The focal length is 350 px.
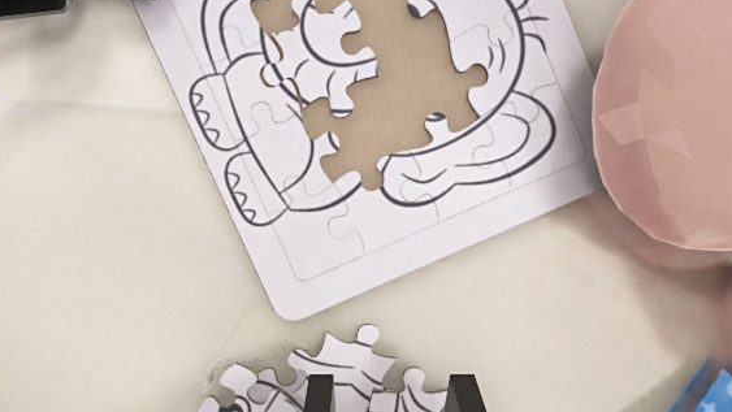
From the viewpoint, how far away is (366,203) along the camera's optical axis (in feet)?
0.412

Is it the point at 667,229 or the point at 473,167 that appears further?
the point at 473,167

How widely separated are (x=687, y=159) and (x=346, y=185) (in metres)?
0.095

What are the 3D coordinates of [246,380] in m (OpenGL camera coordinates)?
(-0.044, -0.063, -0.122)

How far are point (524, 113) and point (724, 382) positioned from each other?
0.114 metres

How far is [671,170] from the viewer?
3.71 inches

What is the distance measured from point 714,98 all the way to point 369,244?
0.323 feet

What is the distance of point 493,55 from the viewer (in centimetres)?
12.8

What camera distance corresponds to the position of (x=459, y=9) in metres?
0.128

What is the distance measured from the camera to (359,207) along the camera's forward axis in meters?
0.125

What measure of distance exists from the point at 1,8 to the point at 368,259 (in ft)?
0.436

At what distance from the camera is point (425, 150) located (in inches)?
4.98

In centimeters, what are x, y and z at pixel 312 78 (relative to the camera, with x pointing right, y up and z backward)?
(-1.9, 4.3, -12.7)

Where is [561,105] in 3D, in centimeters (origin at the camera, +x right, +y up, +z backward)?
(6.7, 3.4, -12.7)

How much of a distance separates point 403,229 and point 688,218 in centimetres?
7.9

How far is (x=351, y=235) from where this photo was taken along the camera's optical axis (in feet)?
0.410

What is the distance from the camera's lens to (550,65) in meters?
0.128

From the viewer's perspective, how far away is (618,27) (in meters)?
0.105

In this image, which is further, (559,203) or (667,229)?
(559,203)

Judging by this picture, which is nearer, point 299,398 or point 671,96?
point 671,96

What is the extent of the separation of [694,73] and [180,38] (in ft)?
0.495
